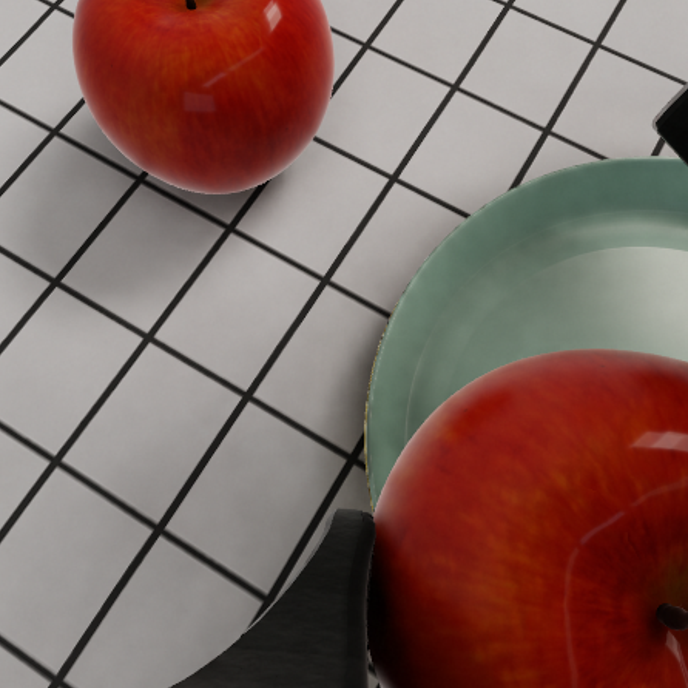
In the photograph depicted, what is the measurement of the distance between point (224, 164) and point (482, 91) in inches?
4.60

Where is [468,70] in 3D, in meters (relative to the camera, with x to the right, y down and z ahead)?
(0.049, -0.108, 0.269)

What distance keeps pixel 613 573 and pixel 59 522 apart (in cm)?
17.4

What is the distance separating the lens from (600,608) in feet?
0.289

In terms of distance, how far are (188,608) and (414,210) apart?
0.494 feet

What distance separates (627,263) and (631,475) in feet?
0.528

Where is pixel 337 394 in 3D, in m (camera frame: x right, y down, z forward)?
(-0.002, 0.016, 0.226)

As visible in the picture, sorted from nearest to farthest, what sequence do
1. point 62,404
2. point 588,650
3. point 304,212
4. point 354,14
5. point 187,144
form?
point 588,650, point 187,144, point 62,404, point 304,212, point 354,14

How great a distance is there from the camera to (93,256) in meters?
0.241

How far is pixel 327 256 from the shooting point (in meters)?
0.242

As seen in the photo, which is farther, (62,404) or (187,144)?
(62,404)

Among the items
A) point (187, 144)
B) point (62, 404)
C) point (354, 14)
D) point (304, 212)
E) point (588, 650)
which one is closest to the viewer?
point (588, 650)

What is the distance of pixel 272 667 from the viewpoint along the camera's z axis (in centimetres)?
7.0

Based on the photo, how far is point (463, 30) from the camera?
275 mm

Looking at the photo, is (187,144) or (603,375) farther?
(187,144)

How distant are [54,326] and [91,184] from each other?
5.6cm

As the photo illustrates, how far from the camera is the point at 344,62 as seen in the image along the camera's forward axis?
10.61 inches

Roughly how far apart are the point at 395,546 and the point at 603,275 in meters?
0.160

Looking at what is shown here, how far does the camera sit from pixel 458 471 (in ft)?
0.320

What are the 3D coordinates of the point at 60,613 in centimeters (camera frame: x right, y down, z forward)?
(-8.3, 7.8, 20.4)

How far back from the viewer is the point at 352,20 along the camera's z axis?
0.907ft

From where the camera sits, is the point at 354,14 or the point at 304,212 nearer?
the point at 304,212

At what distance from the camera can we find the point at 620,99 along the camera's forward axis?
0.868ft
